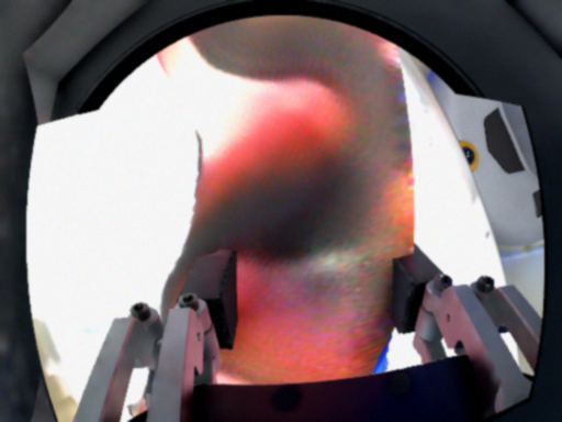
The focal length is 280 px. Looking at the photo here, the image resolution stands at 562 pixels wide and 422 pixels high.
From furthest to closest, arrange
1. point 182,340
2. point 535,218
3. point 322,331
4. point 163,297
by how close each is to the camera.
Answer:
point 535,218 > point 163,297 > point 322,331 > point 182,340

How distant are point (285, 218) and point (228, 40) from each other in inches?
3.17

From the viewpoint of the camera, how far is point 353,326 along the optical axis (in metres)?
0.086

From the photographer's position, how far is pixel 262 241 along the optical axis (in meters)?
0.102

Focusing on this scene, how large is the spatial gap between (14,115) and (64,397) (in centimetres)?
45.3

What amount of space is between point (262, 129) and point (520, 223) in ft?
2.188

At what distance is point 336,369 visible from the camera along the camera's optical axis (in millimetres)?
84

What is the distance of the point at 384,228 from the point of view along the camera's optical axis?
88 mm

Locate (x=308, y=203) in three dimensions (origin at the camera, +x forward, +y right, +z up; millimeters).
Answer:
(98, 10, 2)

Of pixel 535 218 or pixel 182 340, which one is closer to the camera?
pixel 182 340

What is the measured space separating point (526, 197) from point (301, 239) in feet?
2.214

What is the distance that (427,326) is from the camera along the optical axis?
6.8 cm

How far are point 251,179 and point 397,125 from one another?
60mm

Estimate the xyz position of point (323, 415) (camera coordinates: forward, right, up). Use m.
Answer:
(0.037, 0.007, -0.033)

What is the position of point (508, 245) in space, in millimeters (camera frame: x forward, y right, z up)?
(541, 560, -85)

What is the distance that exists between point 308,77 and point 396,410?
105 millimetres

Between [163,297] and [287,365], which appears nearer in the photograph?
[287,365]

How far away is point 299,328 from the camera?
8.7 centimetres

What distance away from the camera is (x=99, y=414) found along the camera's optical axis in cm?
2.9

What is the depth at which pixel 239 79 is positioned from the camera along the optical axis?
0.118m

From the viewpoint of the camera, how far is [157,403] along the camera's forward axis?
0.033 m

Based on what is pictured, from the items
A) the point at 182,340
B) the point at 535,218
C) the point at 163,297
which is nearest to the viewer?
the point at 182,340

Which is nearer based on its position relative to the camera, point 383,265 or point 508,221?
point 383,265
